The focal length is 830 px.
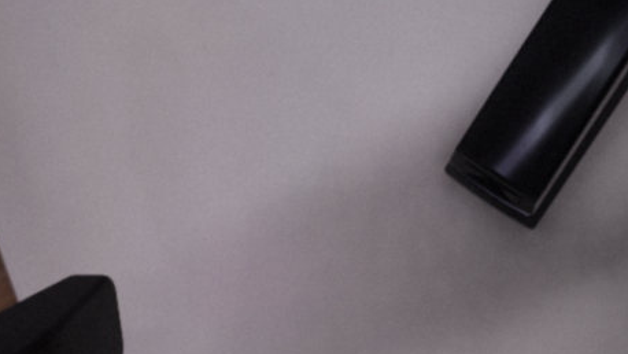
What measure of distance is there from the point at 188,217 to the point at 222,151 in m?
0.027

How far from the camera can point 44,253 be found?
31.9 centimetres

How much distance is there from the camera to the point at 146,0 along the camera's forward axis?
329 millimetres

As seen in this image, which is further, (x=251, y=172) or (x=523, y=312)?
(x=251, y=172)

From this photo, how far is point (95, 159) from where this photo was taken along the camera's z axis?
12.67 inches

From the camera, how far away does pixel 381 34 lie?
307mm

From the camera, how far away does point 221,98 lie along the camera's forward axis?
316 mm

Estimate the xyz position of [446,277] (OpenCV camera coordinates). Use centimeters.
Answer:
(4.6, 3.5, 28.7)

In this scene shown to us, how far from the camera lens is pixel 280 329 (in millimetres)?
297

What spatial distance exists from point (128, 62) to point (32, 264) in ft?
0.274

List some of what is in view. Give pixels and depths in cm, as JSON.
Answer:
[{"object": "black stapler", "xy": [584, 69], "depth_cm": 24.4}]

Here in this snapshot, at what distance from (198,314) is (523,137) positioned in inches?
5.26

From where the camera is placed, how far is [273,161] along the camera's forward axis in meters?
0.307

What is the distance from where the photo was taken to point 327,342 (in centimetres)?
29.3

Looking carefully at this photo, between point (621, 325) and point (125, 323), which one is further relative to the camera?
point (125, 323)

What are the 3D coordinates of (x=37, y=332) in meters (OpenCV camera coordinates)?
(-0.023, 0.013, 0.073)

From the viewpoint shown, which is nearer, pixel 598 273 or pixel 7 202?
pixel 598 273

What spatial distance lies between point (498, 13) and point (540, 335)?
11.7 centimetres
